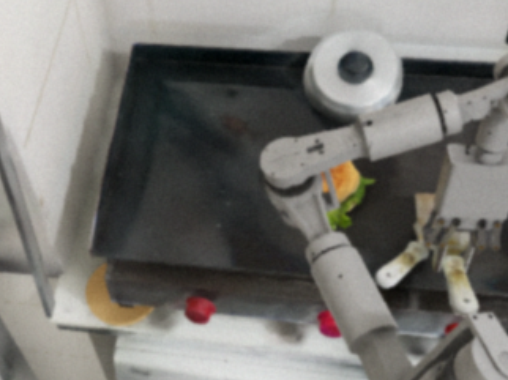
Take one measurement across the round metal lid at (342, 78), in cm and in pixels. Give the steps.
Actual span ≈ 17.2 cm
Edges: (307, 96), (397, 51)
Span in the image = sqrt((397 - 307)^2 + (96 - 51)^2) = 101 px
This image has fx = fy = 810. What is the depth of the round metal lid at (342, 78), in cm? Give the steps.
Depth = focal length * actual span / span in the image = 810 * 17.2 / 101 = 137.9 cm
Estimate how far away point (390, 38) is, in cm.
159.0
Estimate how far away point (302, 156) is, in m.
0.983
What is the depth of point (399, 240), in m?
1.331
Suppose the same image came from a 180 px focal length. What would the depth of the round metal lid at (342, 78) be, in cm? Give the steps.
Depth = focal length * actual span / span in the image = 180 * 17.2 / 101 = 30.7 cm
